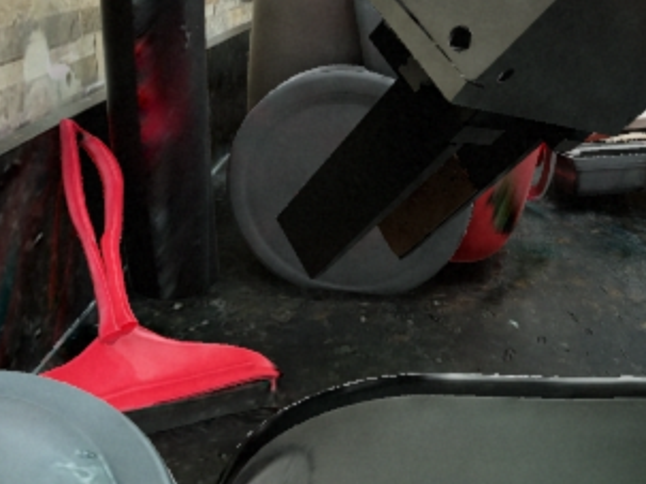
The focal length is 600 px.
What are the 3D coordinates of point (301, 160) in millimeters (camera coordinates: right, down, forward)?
(-12, -47, 349)

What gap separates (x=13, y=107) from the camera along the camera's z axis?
29.6 centimetres

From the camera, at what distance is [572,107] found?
160mm

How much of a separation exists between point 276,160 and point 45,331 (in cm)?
16.6

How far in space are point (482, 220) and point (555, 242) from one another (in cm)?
12.5

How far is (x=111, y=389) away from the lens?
277mm

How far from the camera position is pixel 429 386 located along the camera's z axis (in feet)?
1.03

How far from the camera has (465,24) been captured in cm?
11.1

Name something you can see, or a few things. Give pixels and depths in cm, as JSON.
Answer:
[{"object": "black bottle", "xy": [165, 259], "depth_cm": 35.5}, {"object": "red squeegee", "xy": [165, 372], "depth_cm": 28.8}]

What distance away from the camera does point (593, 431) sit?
31.9cm

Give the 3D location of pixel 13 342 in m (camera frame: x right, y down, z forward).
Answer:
(-0.158, 0.054, 0.281)

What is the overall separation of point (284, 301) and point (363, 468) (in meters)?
0.11

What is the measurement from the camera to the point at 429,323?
352 mm

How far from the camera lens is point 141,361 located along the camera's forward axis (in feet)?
0.94
